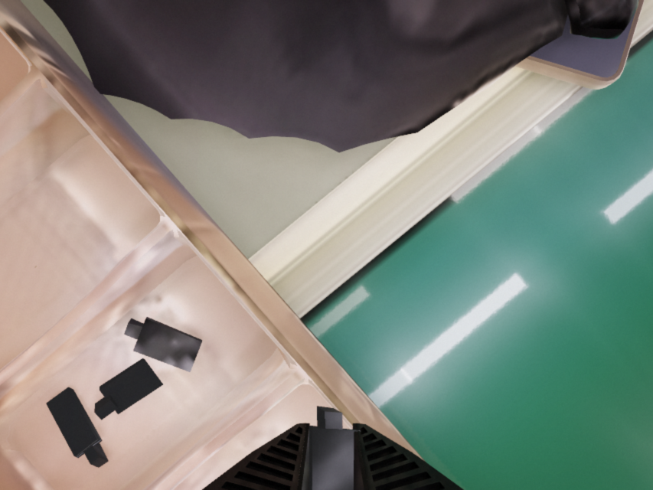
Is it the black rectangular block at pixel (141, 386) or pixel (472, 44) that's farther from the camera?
That would be the black rectangular block at pixel (141, 386).

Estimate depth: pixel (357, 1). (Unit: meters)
The camera is 0.155 meters from pixel (357, 1).

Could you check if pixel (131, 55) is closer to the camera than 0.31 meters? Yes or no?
yes

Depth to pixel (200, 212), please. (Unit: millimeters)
The camera is 183 millimeters from pixel (200, 212).

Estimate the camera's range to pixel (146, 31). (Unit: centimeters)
I'd say 17.6 centimeters.

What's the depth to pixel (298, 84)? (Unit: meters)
Roughly 0.172 meters from the viewpoint.

